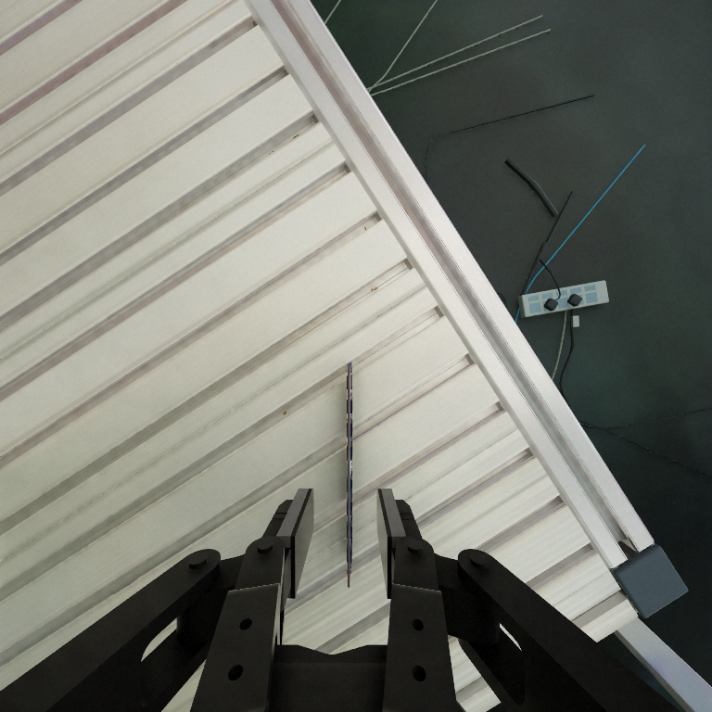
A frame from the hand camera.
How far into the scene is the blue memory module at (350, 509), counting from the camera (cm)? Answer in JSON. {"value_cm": 17.1}
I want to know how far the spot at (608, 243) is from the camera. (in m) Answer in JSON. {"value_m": 0.981}
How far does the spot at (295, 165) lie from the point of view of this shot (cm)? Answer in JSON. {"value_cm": 19.0}
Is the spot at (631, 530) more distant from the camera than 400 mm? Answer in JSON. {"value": false}
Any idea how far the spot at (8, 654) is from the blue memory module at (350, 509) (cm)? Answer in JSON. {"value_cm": 29.5}
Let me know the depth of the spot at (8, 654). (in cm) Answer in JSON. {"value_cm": 20.8}
